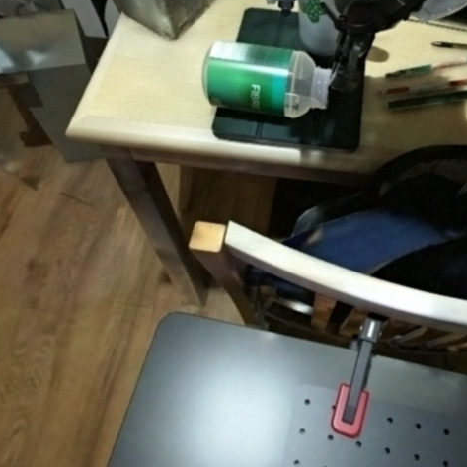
More than 48 mm wide: is that true of the jar? Return a boolean.

True

If you measured the jar with a tape, what would you get along its longest side?

153 mm.

How far is the jar near [226, 87] away from the banded pencil near [397, 73]?

255 mm.

How far off is the green pen near [457, 97] from whoever took this picture?

653 mm.

